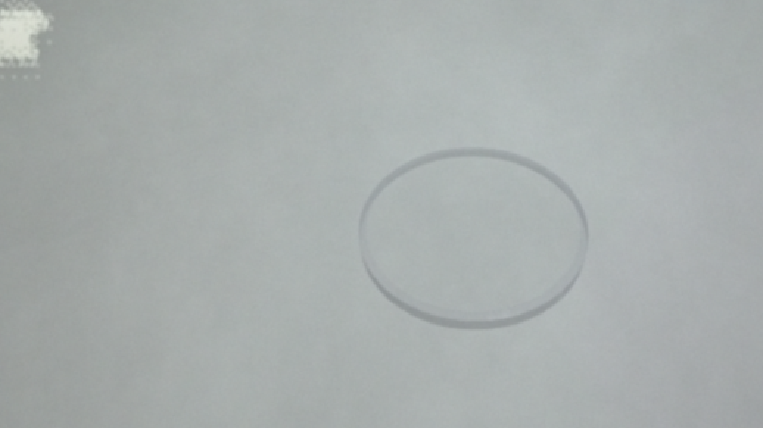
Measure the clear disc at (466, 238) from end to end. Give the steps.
True span ~ 2.7 cm
Opposite edges: (359, 238), (587, 238)
Span in the image = 587 - 359 = 228 px
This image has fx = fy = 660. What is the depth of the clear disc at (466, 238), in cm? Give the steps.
Distance from the camera = focal length * true span / span in the image = 660 * 2.7 / 228 = 7.8 cm
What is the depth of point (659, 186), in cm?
8.7
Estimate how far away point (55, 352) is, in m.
0.073
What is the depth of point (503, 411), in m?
0.066
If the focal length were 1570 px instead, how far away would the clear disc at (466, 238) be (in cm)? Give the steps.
Distance from the camera = focal length * true span / span in the image = 1570 * 2.7 / 228 = 18.6 cm
